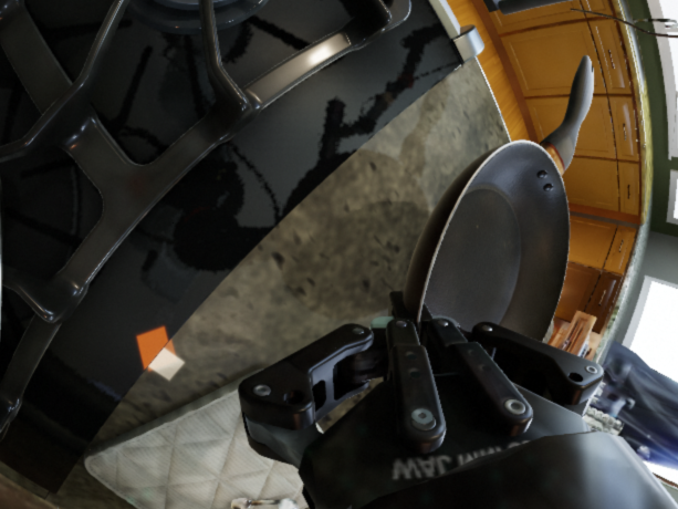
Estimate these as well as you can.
Operator: which is deeper the stovetop grate near (x=112, y=179) or the frying pan near (x=475, y=247)
Robot: The frying pan.
Operator: Looking at this photo, what's the depth of pixel (x=159, y=332) (inches)? No need to be exact. Say it as you would aloud.
Robot: Seven inches.
Operator: What's the difference between how far pixel (x=601, y=311) is and how far pixel (x=49, y=395) is from the camera (inches)? No need to be exact. Say it as you would aloud.
Robot: Forty-seven inches.
Operator: Calculate the distance from the stovetop grate near (x=112, y=179) to the frying pan near (x=475, y=247). Report lengths in inches. No need to be exact. Say it as you would aloud.
Robot: Nine inches.
Operator: Tell me which of pixel (x=62, y=287) and pixel (x=504, y=156) is more distant from the lens.
Robot: Pixel (x=504, y=156).
Operator: What's the camera depth reading for pixel (x=56, y=395) (inches)? No need to be exact. Say it as you would aloud.
Robot: Five inches.
Operator: Need depth of pixel (x=131, y=197) from the camera. Report lengths in inches. No need to be exact. Say it as you would aloud.
Robot: Five inches.
